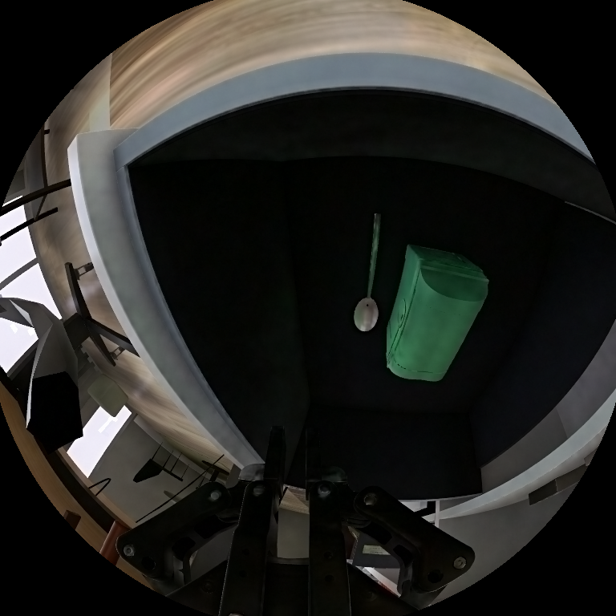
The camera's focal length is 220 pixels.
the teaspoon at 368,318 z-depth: 30.3 cm
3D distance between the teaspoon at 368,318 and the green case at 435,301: 14.2 cm
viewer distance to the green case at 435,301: 16.4 cm
